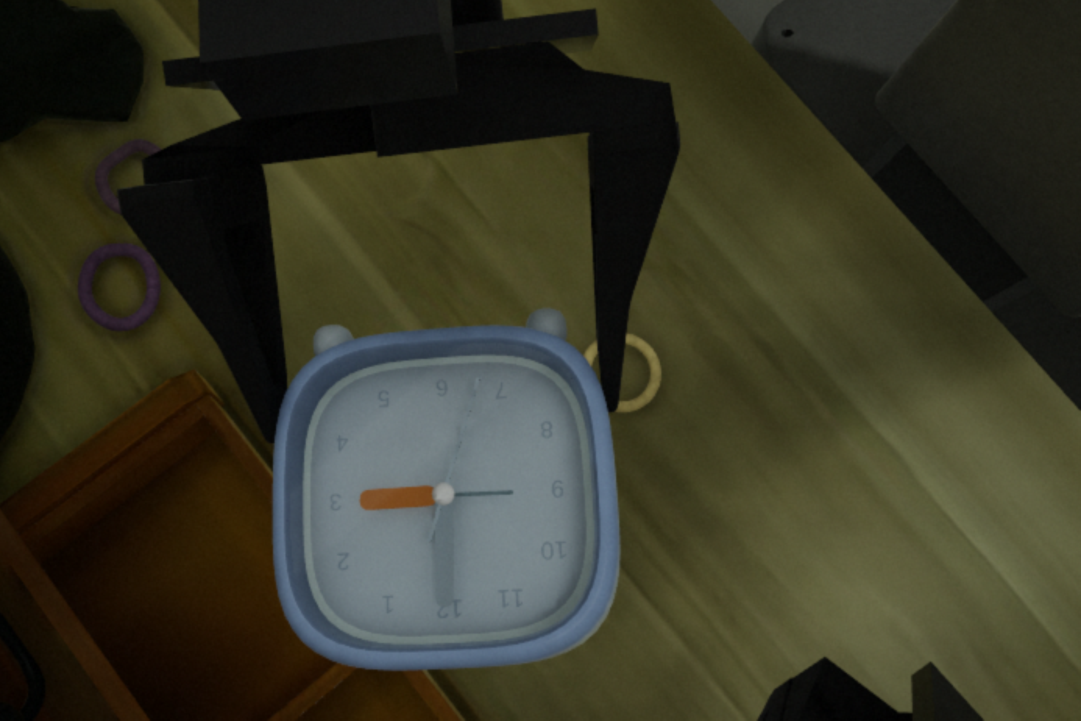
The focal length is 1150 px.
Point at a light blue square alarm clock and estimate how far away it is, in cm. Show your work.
Position in the image: (393, 459)
Opposite edges: (273, 506), (615, 479)
Span in the image = √((615 − 273)² + (506 − 479)²) = 343 px
Real span ≈ 9.0 cm
Depth = focal length × real span / span in the image = 1150 × 9.0 / 343 = 30.2 cm
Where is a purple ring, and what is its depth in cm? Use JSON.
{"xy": [113, 203], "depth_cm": 57.8}
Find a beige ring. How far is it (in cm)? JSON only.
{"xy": [652, 365], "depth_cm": 57.0}
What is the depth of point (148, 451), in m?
0.514
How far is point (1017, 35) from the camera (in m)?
0.522
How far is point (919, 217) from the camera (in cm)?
71.3
